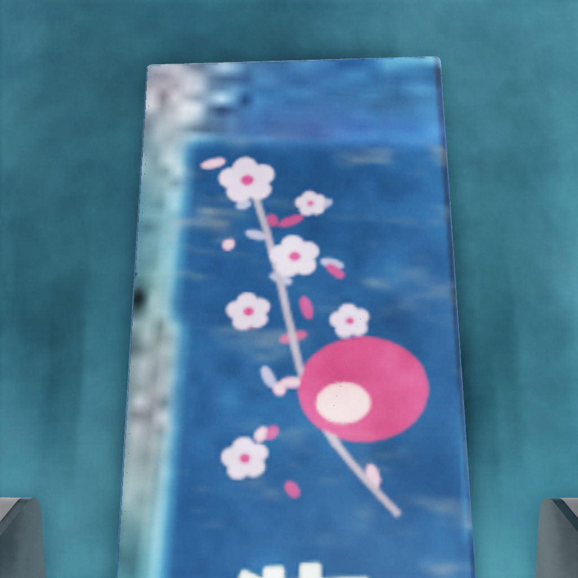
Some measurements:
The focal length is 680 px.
Is the spot at (26, 154) sitting left or right of the fingertips?
(A) left
(B) right
Answer: (A)
Need to align with the dark blue long box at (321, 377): what's my horizontal and vertical correction?
(A) right: 0.5 cm, down: 2.5 cm
(B) right: 0.5 cm, up: 2.5 cm
Answer: (B)
how far do the fingers have to go forward to get to the dark blue long box
Answer: 0.8 cm
What is the projected distance from the fingertips to the spot at (217, 365) along the approach direction?
Answer: 0.9 cm
Determine if the end effector, advanced 4 cm along its pointing direction, would still be short of the spot at (26, 154).
(A) Yes
(B) No
Answer: (A)
Forward distance along the gripper's pointing direction, fingertips to the spot at (363, 146)?
(A) 2.6 cm
(B) 1.4 cm
Answer: (A)
Where does the spot at (363, 146) sit laterally compared with the fingertips?
Answer: right: 1.3 cm
